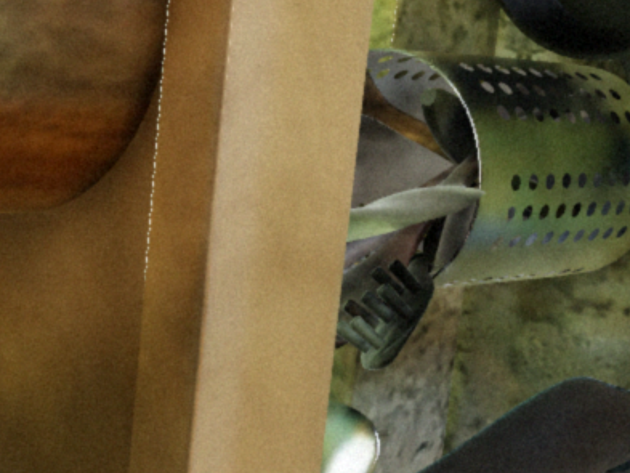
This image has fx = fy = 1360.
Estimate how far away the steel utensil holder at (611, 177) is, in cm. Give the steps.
True size ≈ 11.3 cm
Opposite edges: (505, 57), (529, 278)
Apparent size = √((529 - 505)² + (278 - 57)²) = 222 px
Distance = focal length × true size / apparent size = 1360 × 11.3 / 222 = 69.2 cm
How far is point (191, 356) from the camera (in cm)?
26.7
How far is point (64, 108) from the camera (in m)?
0.260
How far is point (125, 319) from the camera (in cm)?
28.6
